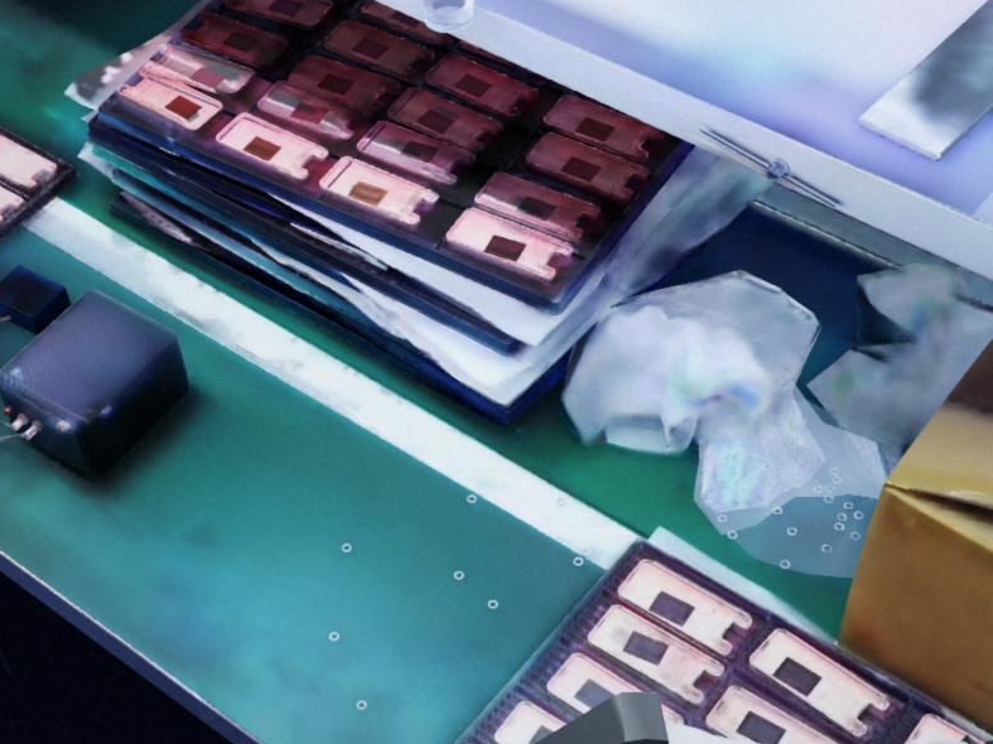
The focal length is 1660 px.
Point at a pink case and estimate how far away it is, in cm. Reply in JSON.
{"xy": [645, 638], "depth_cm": 131.8}
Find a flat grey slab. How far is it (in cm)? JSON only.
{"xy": [964, 100], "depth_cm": 98.4}
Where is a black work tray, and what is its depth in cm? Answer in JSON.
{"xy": [528, 687], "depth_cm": 130.7}
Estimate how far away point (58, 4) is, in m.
1.94
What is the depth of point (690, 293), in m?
1.42
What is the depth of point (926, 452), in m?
1.16
